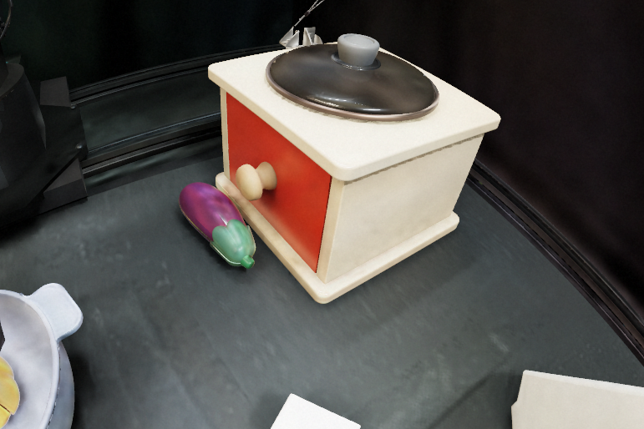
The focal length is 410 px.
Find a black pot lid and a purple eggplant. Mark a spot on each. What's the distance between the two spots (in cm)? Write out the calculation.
Black pot lid: at (344, 81), depth ≈ 21.9 cm
Purple eggplant: at (241, 248), depth ≈ 26.2 cm
Offset in the image plane ≈ 11.5 cm
Depth offset = 26.2 − 21.9 = 4.3 cm
Total distance = √(offset in the image plane² + depth offset²) = √(11.5² + 4.3²) = 12.3 cm
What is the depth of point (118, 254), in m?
0.280
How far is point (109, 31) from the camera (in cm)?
39.7
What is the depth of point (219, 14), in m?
0.450
